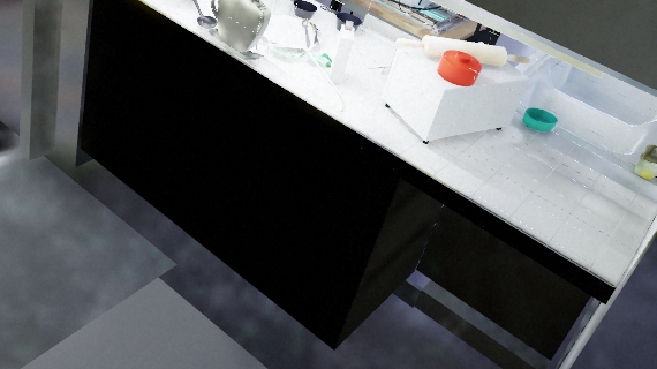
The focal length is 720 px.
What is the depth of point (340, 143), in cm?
215.4
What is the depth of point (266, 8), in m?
2.202
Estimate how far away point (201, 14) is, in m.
2.449
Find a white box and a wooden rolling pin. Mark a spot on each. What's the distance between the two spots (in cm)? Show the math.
White box: at (498, 100), depth ≈ 214.1 cm
Wooden rolling pin: at (483, 50), depth ≈ 212.6 cm
Offset in the image plane ≈ 15.8 cm
Depth offset = 214.1 − 212.6 = 1.5 cm
Straight-line distance = √(offset in the image plane² + depth offset²) = √(15.8² + 1.5²) = 15.9 cm
